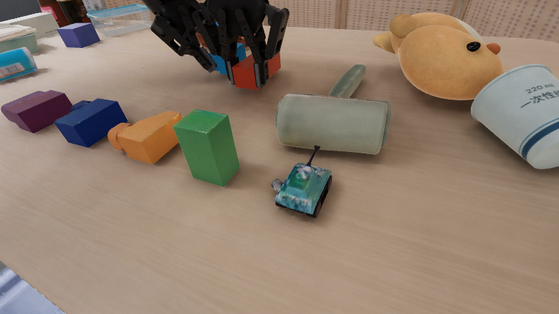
Who's closer to the camera, the long blue rolled package at column 9, row 59 or the surface at column 4, row 243? surface at column 4, row 243
Who's closer to the camera, the green toy block at column 211, row 150 or the purple toy block at column 33, row 113? green toy block
Who's closer to the camera, the surface at column 323, row 128 or the red toy block at column 243, row 67? surface at column 323, row 128
Who's closer to the camera, the surface at column 482, row 115 or the surface at column 297, row 216? surface at column 297, row 216
Who's closer to the camera, the surface at column 212, row 47 or the surface at column 382, row 157? surface at column 382, row 157
Estimate the distance that separates the long blue rolled package at column 9, row 59 and the red toy block at column 243, row 67. [cm] Digits only. 50.6
